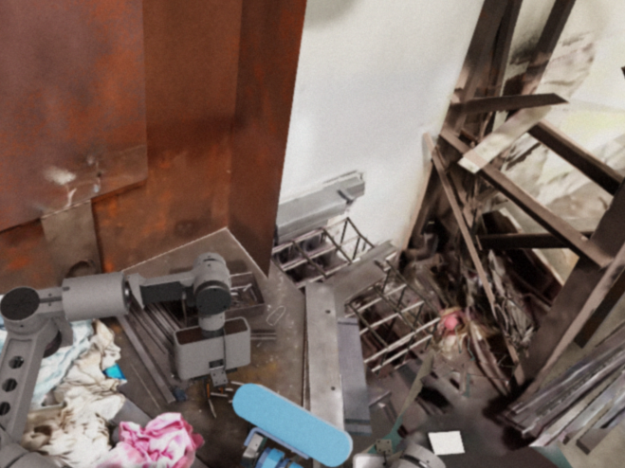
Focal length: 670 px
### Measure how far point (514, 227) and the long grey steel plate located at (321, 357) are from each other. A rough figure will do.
I'd say 1.4 metres.

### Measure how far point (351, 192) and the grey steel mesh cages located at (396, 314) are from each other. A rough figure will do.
I'd say 0.4 metres.

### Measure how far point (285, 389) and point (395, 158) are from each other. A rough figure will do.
I'd say 1.0 metres.

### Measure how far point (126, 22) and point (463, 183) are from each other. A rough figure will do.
I'd say 1.6 metres.

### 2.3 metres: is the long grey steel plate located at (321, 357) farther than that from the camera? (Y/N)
N

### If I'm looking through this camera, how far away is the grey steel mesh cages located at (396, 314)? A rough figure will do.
Roughly 1.8 metres.

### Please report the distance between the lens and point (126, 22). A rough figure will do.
About 1.1 metres.

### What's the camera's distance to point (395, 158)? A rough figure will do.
2.2 metres or so.

